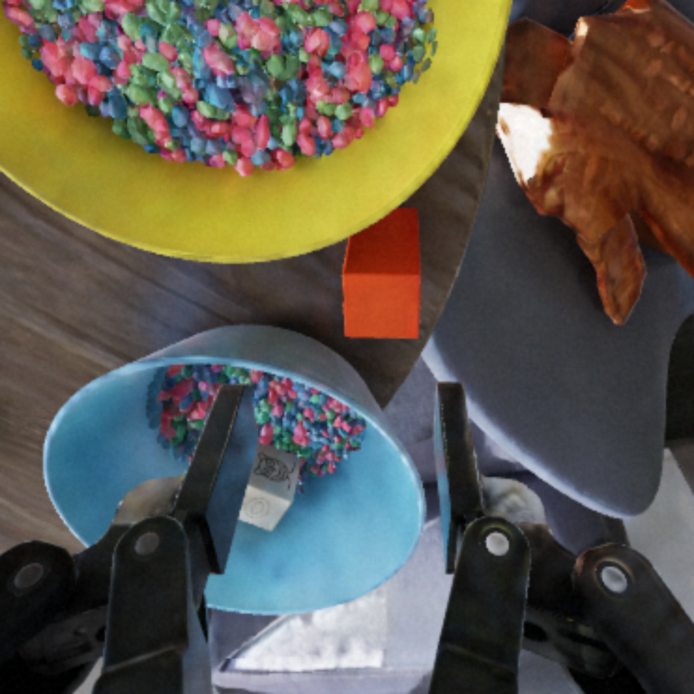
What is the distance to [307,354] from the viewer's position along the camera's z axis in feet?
0.81

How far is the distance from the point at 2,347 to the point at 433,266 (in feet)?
0.78

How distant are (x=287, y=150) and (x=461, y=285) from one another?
1.541 feet

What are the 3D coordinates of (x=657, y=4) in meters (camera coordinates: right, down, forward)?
(0.421, -0.463, 0.643)

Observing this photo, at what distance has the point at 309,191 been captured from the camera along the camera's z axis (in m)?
0.19

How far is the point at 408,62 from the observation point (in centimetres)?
17.0

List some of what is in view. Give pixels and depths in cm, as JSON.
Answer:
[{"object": "blue bowl", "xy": [96, 429], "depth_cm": 28.1}, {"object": "red block", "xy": [390, 294], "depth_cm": 19.8}, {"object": "orange-brown cloth", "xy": [635, 135], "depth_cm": 66.8}]

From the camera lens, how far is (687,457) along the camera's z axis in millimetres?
1683

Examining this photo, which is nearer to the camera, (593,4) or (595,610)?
(595,610)

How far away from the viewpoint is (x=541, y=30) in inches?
26.30

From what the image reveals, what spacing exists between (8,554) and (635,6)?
2.801ft

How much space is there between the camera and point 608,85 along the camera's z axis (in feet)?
2.10

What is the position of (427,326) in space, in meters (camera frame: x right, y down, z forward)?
(0.042, -0.013, 0.280)

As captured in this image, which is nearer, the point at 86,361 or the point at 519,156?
the point at 86,361

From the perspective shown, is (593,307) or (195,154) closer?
(195,154)

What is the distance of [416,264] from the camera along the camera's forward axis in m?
0.20

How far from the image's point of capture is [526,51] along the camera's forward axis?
0.66 m

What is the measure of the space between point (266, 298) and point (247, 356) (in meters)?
0.06
